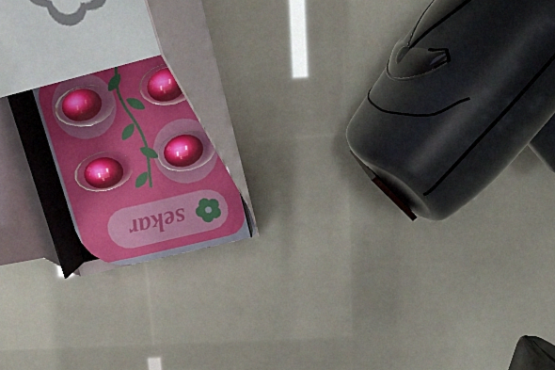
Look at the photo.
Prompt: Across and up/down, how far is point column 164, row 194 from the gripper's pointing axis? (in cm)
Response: 3.3 to the left; 2.9 down

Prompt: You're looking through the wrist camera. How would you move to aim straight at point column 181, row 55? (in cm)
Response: 1.5 to the left; 4.5 up

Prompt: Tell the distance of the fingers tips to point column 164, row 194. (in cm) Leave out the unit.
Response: 12.9

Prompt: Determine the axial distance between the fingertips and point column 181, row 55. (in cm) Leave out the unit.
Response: 4.7

